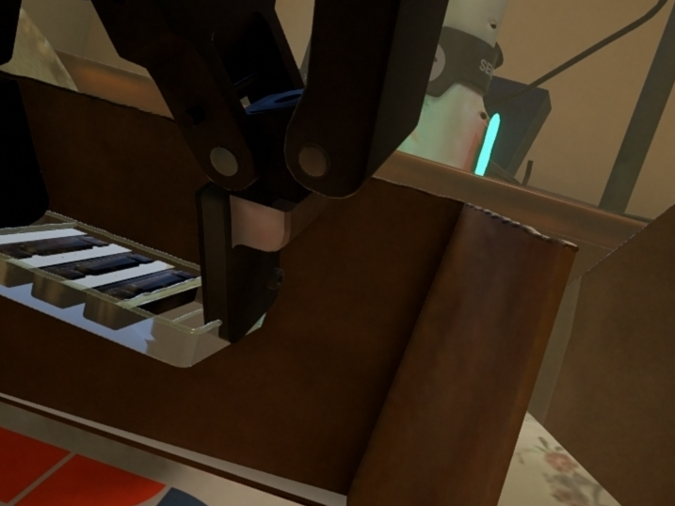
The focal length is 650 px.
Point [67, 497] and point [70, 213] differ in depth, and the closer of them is point [67, 497].
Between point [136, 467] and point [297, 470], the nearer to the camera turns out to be point [136, 467].
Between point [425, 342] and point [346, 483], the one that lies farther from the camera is point [346, 483].
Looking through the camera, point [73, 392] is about 20.8 centimeters away.
